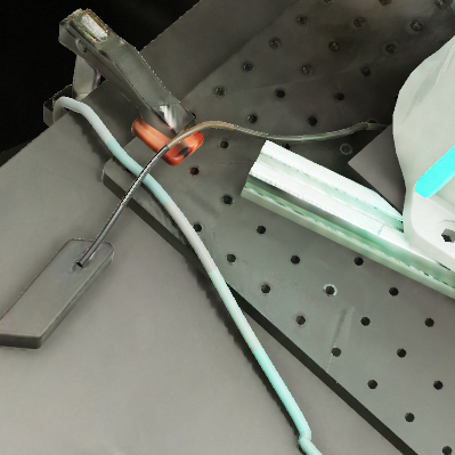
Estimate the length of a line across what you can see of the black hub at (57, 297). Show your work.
Real size ≈ 2.5 cm
Opposite edges: (35, 278), (71, 309)
Size in the image = √((71 - 35)² + (309 - 278)²) = 48 px
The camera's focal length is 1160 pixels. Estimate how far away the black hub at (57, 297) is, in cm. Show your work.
Distance = focal length · real size / size in the image = 1160 · 2.5 / 48 = 60.4 cm
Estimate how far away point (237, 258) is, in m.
0.637
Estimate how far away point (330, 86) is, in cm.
69.2
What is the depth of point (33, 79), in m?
1.113
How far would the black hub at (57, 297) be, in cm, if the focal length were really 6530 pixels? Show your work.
Distance = focal length · real size / size in the image = 6530 · 2.5 / 48 = 340.1 cm
